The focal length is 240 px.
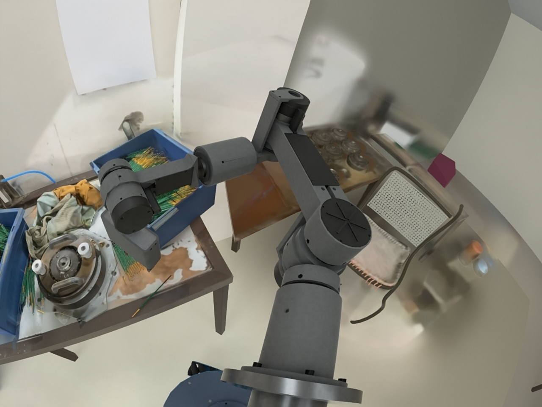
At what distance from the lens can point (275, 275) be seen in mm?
412

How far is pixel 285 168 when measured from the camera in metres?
0.40

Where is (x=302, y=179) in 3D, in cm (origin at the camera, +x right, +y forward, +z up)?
(4.6, 35.5, 3.5)

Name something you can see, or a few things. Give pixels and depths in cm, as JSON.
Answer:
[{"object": "grey green cloth", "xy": [64, 219], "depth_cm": 61.7}]

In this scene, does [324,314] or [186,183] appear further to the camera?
[186,183]

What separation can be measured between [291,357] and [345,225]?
0.17 m

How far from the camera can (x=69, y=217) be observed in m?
0.63

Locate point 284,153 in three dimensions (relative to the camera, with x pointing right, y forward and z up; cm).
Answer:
(2.2, 40.1, 8.3)

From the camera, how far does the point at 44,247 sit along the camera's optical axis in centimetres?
53.5

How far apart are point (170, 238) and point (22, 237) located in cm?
56.7

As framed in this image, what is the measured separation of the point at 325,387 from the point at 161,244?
2.179 feet

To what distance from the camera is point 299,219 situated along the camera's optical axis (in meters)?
0.38

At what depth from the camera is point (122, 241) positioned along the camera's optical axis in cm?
43.3

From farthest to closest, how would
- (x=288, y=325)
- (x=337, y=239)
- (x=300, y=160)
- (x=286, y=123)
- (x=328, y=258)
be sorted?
(x=286, y=123) > (x=300, y=160) > (x=328, y=258) > (x=337, y=239) > (x=288, y=325)

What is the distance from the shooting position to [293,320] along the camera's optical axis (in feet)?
0.84

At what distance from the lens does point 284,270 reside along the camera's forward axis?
37.6 centimetres

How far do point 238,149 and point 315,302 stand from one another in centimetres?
27.3

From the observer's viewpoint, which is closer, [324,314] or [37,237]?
[324,314]
